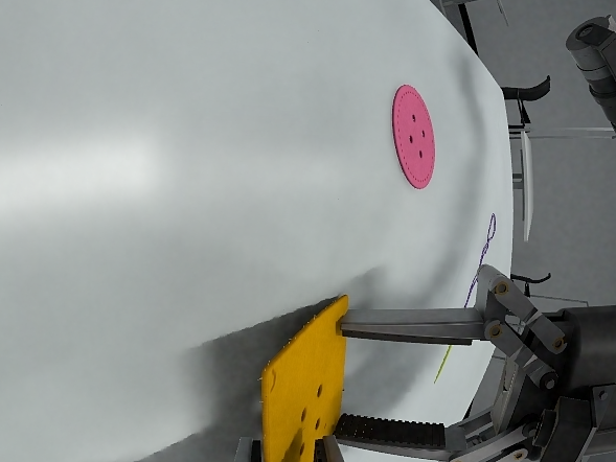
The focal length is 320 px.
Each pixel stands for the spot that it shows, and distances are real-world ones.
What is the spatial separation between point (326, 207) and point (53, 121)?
12.0 cm

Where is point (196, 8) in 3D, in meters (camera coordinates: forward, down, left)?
(0.094, -0.084, 0.039)

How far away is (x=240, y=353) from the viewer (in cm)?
11.8

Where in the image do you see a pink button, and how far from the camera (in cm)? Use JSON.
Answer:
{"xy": [412, 129], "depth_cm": 22.3}

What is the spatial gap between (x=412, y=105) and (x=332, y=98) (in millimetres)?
103

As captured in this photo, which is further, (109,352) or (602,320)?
(602,320)

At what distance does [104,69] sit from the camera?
0.07m

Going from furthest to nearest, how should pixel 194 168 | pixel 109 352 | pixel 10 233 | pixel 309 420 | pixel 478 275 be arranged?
pixel 478 275, pixel 309 420, pixel 194 168, pixel 109 352, pixel 10 233

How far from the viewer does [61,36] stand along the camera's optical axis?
61mm

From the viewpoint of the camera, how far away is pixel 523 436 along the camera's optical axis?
0.371ft

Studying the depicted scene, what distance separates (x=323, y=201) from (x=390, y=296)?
97mm

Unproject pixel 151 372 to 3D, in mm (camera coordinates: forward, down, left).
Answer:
(90, 48, 52)

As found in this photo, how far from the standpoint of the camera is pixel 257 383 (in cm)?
12.5

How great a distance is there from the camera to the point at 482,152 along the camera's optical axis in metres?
0.45

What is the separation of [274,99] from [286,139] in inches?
0.70

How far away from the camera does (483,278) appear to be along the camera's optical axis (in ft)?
0.44

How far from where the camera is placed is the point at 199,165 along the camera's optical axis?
0.333 ft

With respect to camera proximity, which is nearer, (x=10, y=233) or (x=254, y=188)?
(x=10, y=233)
